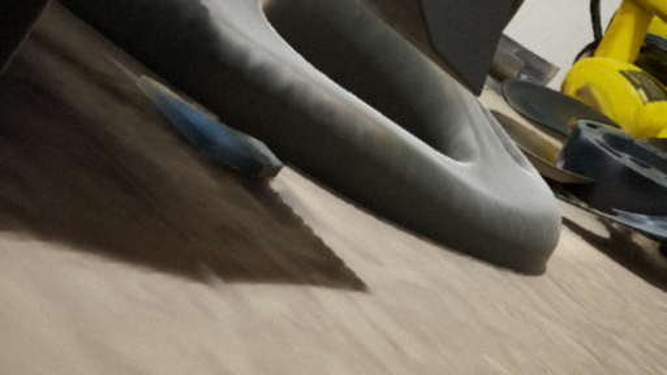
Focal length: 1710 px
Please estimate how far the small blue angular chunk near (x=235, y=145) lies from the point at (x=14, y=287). approx. 23.4 cm
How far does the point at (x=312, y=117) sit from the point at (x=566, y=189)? approx. 50.9 cm
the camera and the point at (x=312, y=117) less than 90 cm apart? yes
